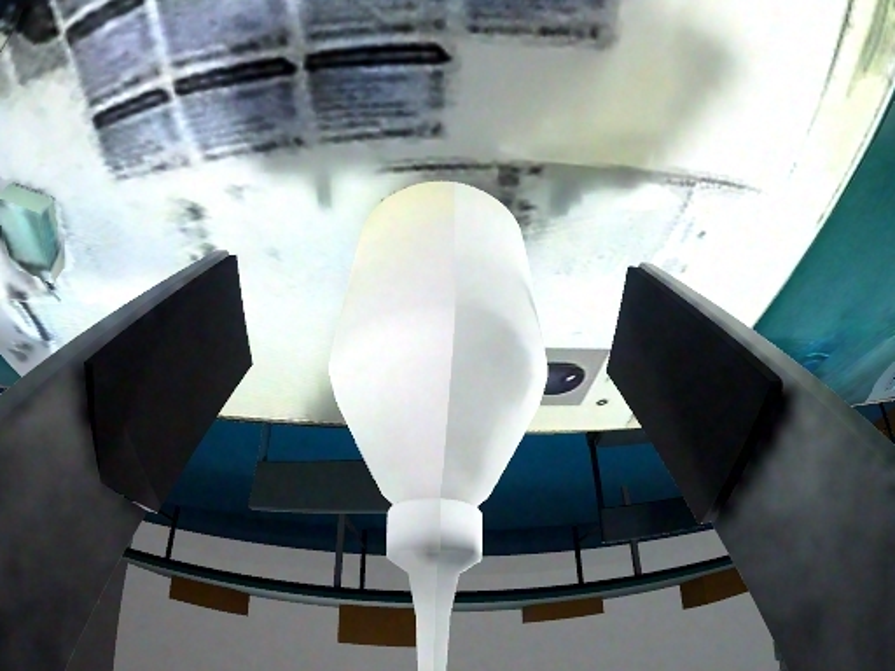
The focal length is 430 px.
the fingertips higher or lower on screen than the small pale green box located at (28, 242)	lower
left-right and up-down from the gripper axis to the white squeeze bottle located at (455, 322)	right by 0.006 metres, down by 0.010 metres
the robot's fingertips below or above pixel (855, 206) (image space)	below
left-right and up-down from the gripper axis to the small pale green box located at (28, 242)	left by 0.229 metres, up by 0.017 metres
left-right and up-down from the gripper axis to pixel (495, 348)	right by 0.017 metres, down by 0.017 metres
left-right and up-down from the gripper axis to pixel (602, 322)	right by 0.098 metres, down by 0.060 metres
